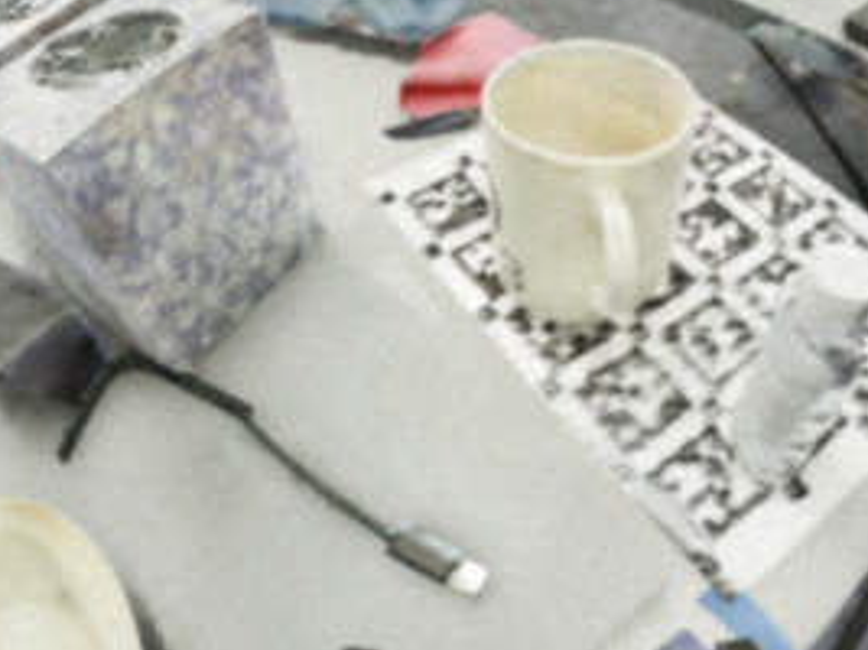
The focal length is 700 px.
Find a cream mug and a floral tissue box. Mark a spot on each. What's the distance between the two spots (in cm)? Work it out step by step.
Cream mug: at (554, 196), depth ~ 25.2 cm
Floral tissue box: at (118, 141), depth ~ 21.6 cm
Offset in the image plane ~ 15.6 cm
Depth offset = 25.2 - 21.6 = 3.6 cm
Distance = sqrt(offset in the image plane**2 + depth offset**2) = sqrt(15.6**2 + 3.6**2) = 16.0 cm
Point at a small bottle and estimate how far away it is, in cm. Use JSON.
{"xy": [788, 420], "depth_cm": 21.6}
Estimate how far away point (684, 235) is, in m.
0.339
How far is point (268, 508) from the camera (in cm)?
25.0
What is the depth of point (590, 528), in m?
0.239
